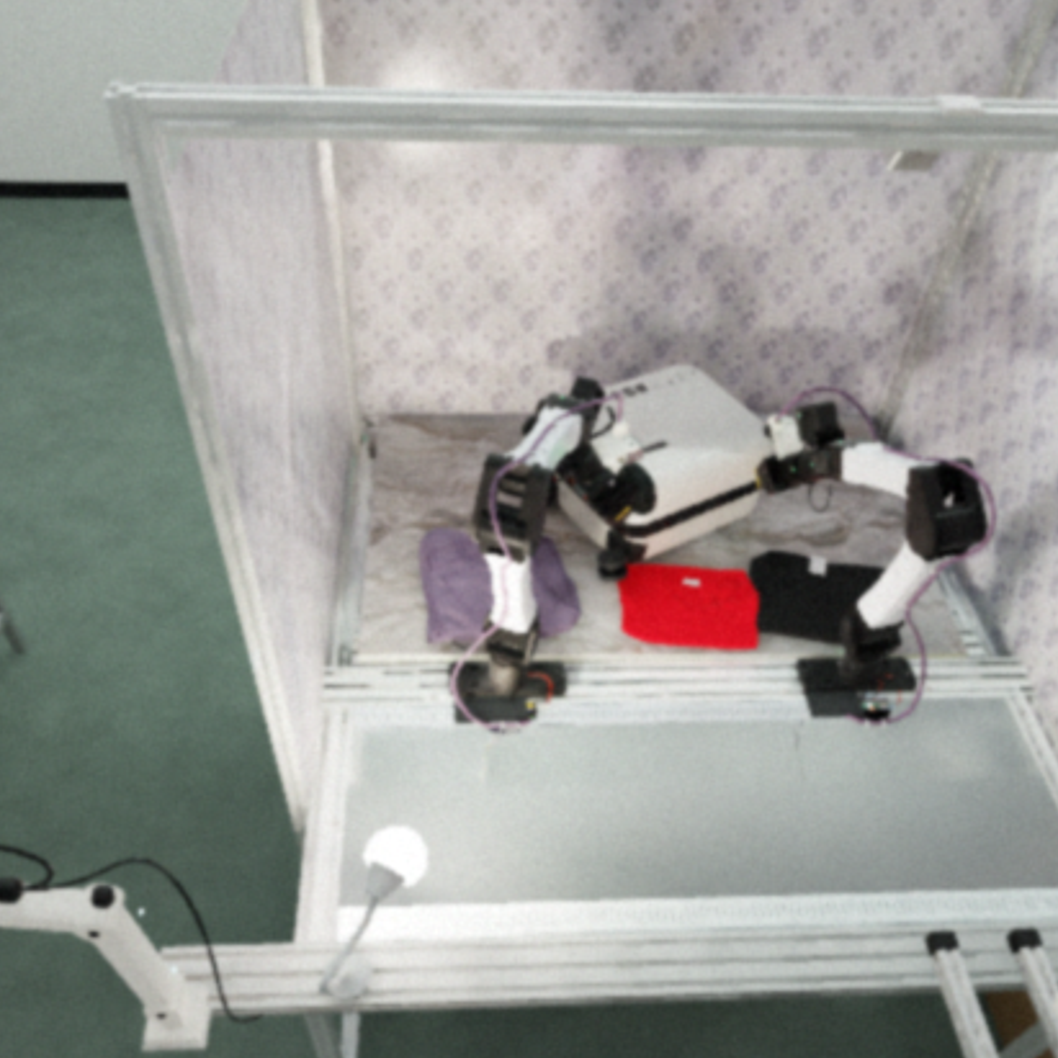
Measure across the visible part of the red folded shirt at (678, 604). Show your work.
True size ≈ 24.9 cm
Opposite edges: (620, 601), (756, 610)
Size in pixels = √((756 - 620)² + (610 - 601)²) = 136 px
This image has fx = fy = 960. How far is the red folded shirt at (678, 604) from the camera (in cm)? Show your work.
Distance from the camera = focal length · true size / size in pixels = 960 · 24.9 / 136 = 175.8 cm
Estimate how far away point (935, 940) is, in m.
1.34
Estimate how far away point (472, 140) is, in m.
0.77
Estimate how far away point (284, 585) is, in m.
1.29
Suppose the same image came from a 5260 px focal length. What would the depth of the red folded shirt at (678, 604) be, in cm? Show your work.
Distance from the camera = focal length · true size / size in pixels = 5260 · 24.9 / 136 = 963.0 cm
